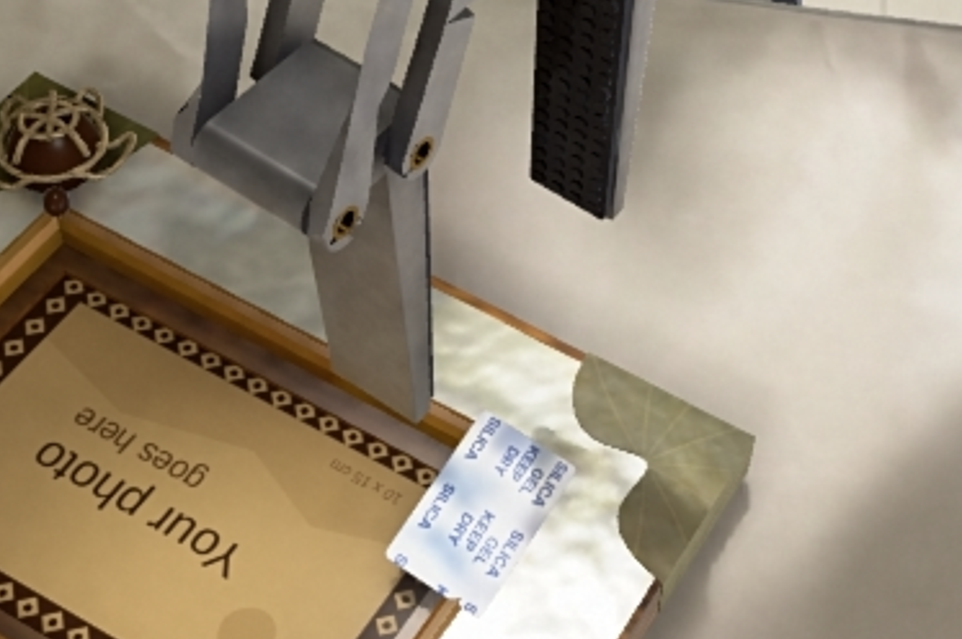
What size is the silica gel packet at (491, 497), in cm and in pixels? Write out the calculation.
True size: about 4.3 cm
Edges: (432, 587), (531, 438)
Apparent size = sqrt((531 - 432)^2 + (587 - 438)^2) = 179 px
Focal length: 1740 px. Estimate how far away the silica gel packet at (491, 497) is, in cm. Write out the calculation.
Depth = focal length * true size / apparent size = 1740 * 4.3 / 179 = 41.8 cm
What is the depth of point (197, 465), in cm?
42.4
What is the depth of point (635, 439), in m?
0.429
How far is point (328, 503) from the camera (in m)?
0.421
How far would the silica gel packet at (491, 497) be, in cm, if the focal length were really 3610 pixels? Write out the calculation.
Depth = focal length * true size / apparent size = 3610 * 4.3 / 179 = 86.7 cm
